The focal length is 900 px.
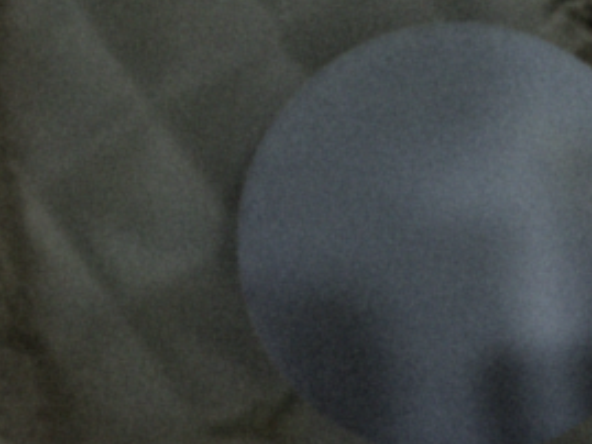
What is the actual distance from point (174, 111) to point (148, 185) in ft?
0.05

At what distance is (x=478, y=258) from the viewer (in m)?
0.15

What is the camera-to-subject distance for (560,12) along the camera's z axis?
0.18m

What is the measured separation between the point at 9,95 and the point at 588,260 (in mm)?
123

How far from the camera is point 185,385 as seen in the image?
0.628 feet

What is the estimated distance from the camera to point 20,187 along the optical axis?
7.73 inches

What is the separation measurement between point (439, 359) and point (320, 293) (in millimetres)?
23

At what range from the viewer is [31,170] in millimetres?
196

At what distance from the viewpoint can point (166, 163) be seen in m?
0.19

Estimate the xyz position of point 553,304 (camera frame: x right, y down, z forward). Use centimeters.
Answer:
(4.4, 1.4, 15.0)

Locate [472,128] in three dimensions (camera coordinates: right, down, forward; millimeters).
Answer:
(30, -16, 151)

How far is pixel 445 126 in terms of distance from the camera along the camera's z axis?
0.499 ft

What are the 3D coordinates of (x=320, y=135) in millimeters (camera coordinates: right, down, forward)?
(4, -15, 156)

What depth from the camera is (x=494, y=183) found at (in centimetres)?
15.1

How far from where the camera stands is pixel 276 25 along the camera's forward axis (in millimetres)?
187
